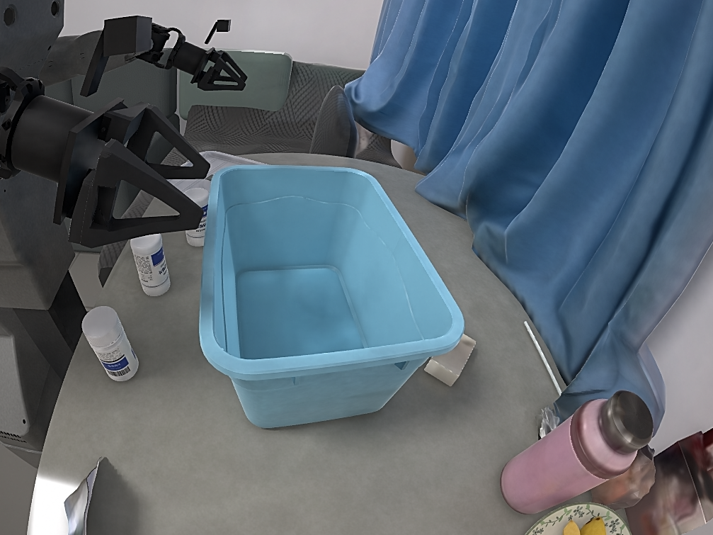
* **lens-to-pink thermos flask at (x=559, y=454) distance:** 0.250m
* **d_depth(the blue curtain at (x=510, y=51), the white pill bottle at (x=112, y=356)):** 0.292m
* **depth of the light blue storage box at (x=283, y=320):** 0.455m
